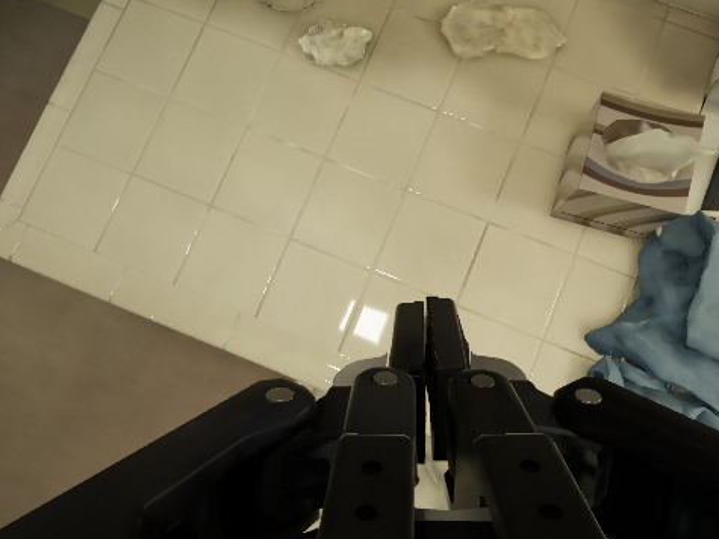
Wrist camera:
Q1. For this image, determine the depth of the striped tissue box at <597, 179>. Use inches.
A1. 25.5 in

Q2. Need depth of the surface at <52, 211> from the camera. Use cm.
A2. 82.6 cm

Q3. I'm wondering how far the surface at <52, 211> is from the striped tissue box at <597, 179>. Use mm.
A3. 661 mm

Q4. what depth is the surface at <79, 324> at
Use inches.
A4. 68.9 in

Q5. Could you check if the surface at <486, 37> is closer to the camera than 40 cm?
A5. no

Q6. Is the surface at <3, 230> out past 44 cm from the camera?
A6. yes

